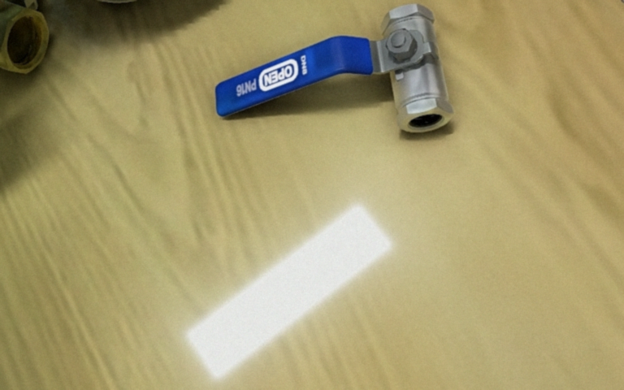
the small silver ball valve at (267,82) observed depth ... 275 mm
point-to-point distance the small silver ball valve at (267,82)–pixel (474,253) ... 116 mm
real distance pixel (417,166) to pixel (316,188) ... 46 mm
viewer distance to pixel (504,254) ... 259 mm
far object pixel (20,137) vs pixel (529,382) ... Pixel (20,137)
range to pixel (316,188) ... 275 mm
